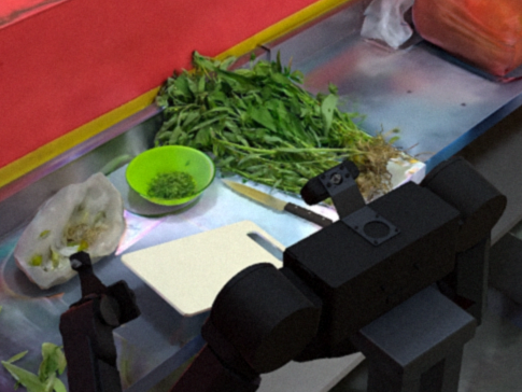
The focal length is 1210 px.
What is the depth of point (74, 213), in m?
2.387
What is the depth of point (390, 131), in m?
2.758
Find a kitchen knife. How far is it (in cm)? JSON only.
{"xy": [291, 209], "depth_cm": 248.1}
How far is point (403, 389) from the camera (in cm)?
178.1
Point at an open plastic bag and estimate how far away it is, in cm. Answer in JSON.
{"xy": [44, 237], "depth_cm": 230.6}
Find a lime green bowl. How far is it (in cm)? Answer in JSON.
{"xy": [154, 165], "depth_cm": 253.7}
